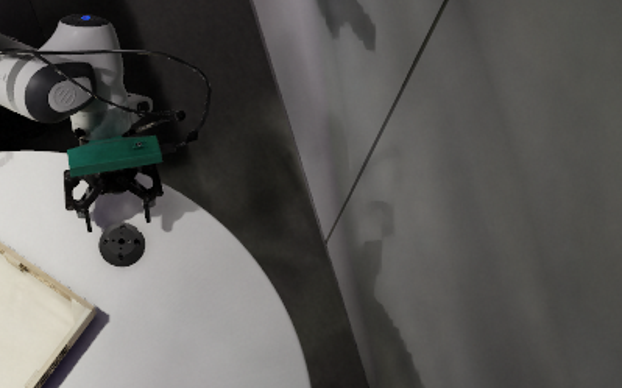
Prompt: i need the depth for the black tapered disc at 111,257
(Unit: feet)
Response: About 6.2 feet.

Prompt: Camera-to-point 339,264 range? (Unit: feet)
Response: About 9.7 feet.

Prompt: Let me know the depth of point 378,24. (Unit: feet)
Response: About 6.8 feet.

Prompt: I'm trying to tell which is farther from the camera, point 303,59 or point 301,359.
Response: Point 303,59.

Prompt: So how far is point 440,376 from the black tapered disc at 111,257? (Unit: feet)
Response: About 2.4 feet.

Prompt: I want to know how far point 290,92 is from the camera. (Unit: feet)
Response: About 9.9 feet.

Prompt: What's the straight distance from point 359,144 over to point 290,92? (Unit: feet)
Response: About 2.0 feet.

